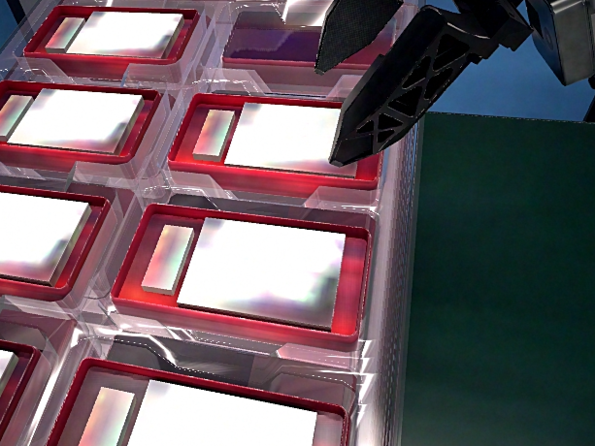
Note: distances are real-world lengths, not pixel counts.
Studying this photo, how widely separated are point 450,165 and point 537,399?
0.189 m

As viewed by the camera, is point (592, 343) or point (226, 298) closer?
point (226, 298)

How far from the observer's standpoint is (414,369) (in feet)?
1.217

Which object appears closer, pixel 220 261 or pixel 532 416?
pixel 220 261

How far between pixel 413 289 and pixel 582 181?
161 millimetres

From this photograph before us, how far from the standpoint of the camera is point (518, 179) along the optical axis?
46.1 cm

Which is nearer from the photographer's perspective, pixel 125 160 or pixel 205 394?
pixel 205 394

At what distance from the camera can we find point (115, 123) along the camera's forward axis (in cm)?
33.2

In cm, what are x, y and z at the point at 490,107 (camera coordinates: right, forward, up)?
(50.4, 160.0, 30.7)

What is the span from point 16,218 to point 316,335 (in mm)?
168

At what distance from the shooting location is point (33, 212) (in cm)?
29.3

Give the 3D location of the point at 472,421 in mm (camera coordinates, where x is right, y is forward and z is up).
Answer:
(100, 351, -115)

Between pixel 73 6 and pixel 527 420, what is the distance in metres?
0.405

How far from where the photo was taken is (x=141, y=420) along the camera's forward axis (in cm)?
22.5

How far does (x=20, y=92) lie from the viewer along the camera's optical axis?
364 mm

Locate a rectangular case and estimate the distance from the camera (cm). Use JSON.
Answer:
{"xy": [268, 291], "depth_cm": 26.0}

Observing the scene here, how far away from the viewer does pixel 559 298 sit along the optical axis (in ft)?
1.309

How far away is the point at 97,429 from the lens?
0.738 feet
